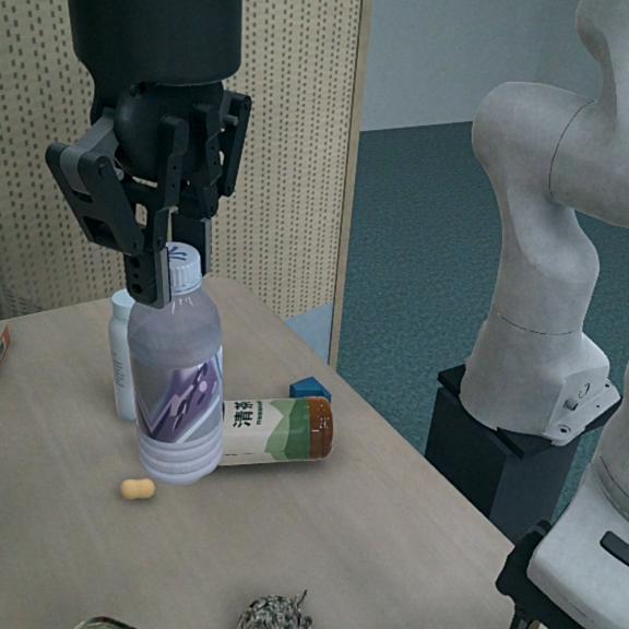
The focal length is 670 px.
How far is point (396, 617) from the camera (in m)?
0.59
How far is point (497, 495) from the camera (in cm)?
83.1
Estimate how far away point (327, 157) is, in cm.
158.6
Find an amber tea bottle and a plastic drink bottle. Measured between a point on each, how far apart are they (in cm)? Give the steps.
Amber tea bottle: at (256, 438), depth ≈ 68.5 cm
Plastic drink bottle: at (175, 341), depth ≈ 38.0 cm
Difference in the image plane ≈ 11.4 cm
Depth difference = 68.5 - 38.0 = 30.5 cm
Straight-line distance = √(difference in the image plane² + depth difference²) = √(11.4² + 30.5²) = 32.6 cm
